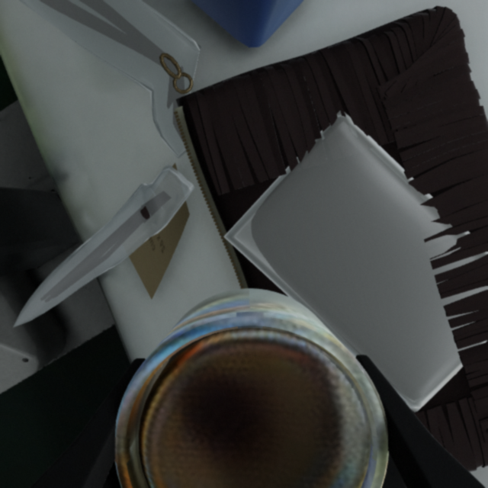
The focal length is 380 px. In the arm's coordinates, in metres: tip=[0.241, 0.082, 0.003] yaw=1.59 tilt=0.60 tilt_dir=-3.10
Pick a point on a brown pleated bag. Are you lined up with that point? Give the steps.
Brown pleated bag: pixel (384, 97)
Where the gripper would land if lowered straight down: (249, 359)
Gap right in the picture ≈ 0.077 m
Gap up in the picture ≈ 0.115 m
Picture right, in the arm's axes = (cos(yaw), sin(yaw)) = (cos(1.59), sin(1.59)) = (-0.019, 1.000)
Picture up, in the arm's axes = (-sin(yaw), cos(yaw)) = (-1.000, -0.019)
Move = gap right · picture right + gap up · picture up = 0.077 · (-0.019, 1.000) + 0.115 · (-1.000, -0.019) = (-0.116, 0.075) m
Target = tip + move = (0.241, 0.082) + (-0.116, 0.075) = (0.125, 0.157) m
Length of the move = √((-0.116)² + 0.075²) = 0.138 m
Lined up (within 0.02 m)? 0.138 ≥ 0.02, so no
